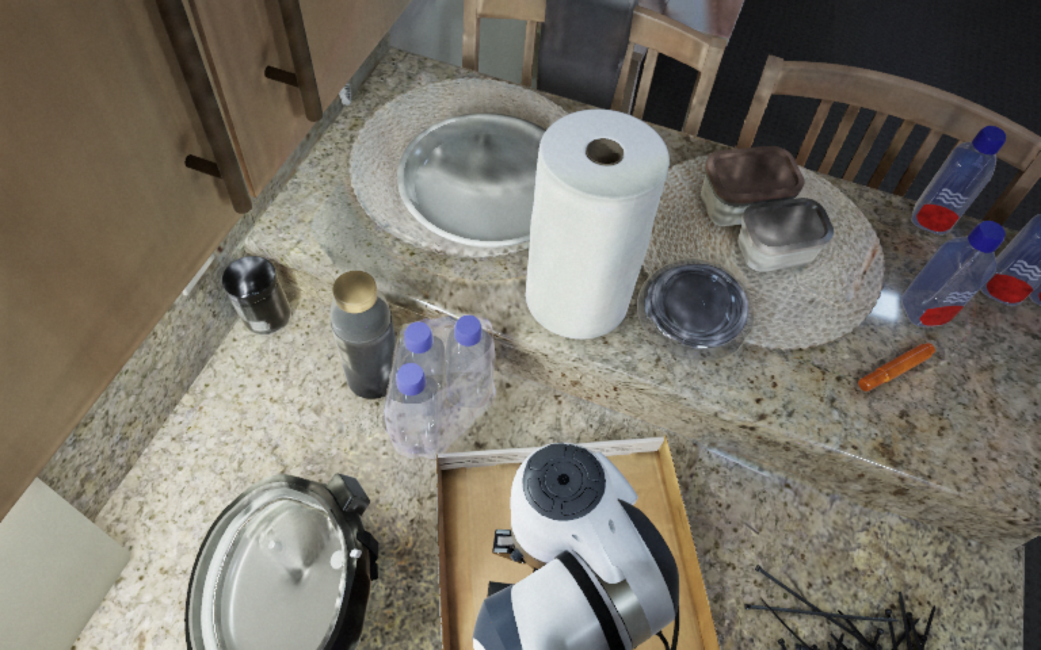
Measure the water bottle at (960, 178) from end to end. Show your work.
Physical size ≈ 18.1 cm
Edge pixels: (925, 230), (997, 127)
Apparent size = sqrt((997 - 925)^2 + (230 - 127)^2) = 126 px
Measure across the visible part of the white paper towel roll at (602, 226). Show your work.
Physical size ≈ 14.8 cm
Edge pixels: (532, 208), (650, 239)
Apparent size = sqrt((650 - 532)^2 + (239 - 208)^2) = 122 px
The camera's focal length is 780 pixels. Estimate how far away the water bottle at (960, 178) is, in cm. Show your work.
Depth = focal length * physical size / apparent size = 780 * 18.1 / 126 = 112.0 cm
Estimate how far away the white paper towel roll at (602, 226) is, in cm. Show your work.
Depth = focal length * physical size / apparent size = 780 * 14.8 / 122 = 94.6 cm
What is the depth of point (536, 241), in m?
0.963
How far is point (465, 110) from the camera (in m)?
1.302
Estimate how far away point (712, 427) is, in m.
1.077
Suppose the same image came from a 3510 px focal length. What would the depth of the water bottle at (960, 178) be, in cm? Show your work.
Depth = focal length * physical size / apparent size = 3510 * 18.1 / 126 = 504.2 cm
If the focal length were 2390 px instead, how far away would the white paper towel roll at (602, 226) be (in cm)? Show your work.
Depth = focal length * physical size / apparent size = 2390 * 14.8 / 122 = 289.9 cm
